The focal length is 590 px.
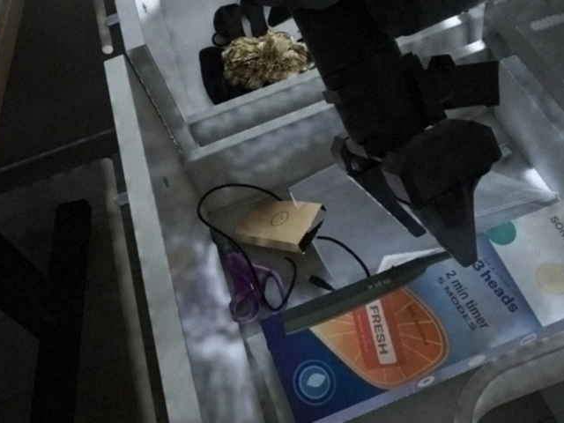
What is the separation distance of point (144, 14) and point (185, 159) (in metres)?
0.145

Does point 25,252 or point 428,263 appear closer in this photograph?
point 428,263

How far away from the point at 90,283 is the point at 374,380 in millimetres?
1070

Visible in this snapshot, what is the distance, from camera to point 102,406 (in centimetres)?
119.7

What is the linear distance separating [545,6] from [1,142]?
135.1 cm

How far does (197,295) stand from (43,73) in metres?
1.117

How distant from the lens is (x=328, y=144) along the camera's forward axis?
60.4cm

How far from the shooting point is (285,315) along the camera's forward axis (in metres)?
0.463

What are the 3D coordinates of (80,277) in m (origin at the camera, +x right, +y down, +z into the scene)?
(-0.426, 0.139, 1.251)

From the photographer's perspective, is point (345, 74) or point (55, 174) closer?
point (345, 74)

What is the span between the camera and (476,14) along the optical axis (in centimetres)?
58.3

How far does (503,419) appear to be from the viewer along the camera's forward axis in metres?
1.041

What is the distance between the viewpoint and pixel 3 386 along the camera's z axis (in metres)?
1.265

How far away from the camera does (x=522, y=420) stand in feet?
3.394

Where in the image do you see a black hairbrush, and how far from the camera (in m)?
(225, 16), 0.781 m

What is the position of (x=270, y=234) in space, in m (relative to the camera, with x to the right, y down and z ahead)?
(-0.011, 0.022, 0.568)

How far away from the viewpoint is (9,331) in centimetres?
133.9

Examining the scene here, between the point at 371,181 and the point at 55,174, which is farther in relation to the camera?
the point at 55,174
